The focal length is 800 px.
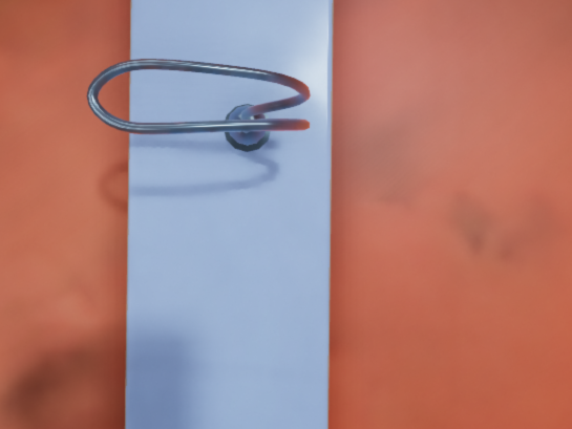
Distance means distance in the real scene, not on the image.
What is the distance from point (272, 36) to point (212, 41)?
1.0 cm

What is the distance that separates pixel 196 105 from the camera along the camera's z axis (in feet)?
0.44

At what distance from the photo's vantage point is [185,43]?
13.3 cm

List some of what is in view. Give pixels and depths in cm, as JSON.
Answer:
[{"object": "white hanger bar", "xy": [216, 15], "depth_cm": 13.3}]

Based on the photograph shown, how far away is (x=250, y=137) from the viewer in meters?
0.13

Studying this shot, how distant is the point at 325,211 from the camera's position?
0.13m

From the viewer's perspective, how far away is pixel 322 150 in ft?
0.44

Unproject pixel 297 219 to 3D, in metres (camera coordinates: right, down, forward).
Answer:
(0.002, 0.001, 0.134)

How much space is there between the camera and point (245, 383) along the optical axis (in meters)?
0.13

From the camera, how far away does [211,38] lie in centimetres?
13.3

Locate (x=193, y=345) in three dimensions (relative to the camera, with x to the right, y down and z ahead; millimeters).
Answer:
(-15, 22, 133)

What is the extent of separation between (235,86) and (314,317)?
1.61 inches

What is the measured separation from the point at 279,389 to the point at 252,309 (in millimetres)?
14

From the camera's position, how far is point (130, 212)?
0.436ft
